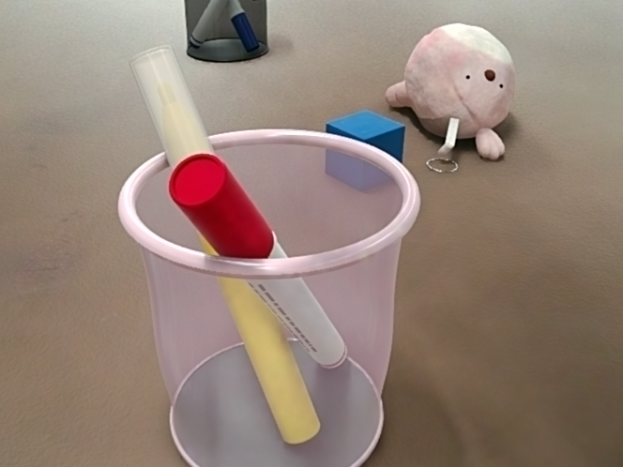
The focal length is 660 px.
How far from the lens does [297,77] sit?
1.958 feet

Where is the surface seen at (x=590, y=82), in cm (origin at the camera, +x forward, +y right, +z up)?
(58.3, 23.8, 12.8)

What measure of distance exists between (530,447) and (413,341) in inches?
2.64

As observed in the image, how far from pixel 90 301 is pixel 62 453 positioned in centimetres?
9.2

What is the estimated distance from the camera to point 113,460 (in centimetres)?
22.9

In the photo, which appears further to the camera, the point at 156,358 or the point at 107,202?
the point at 107,202

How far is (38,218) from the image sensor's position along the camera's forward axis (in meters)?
0.38

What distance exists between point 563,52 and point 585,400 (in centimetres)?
48.8

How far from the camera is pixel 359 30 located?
2.413 ft

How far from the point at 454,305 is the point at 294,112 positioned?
10.22 inches

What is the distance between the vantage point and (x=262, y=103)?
53.9cm

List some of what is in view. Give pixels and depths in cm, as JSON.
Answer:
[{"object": "pink plush animal keyring", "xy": [463, 62], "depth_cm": 44.5}, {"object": "translucent pink cup", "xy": [290, 324], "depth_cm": 17.8}]

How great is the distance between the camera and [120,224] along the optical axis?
0.37 m

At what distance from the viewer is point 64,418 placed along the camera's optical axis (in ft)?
0.81

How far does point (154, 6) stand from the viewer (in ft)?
2.76

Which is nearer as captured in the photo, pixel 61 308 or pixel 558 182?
pixel 61 308

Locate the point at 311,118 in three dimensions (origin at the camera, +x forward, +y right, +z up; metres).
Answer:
(0.511, -0.001, 0.088)

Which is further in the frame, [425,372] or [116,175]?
[116,175]
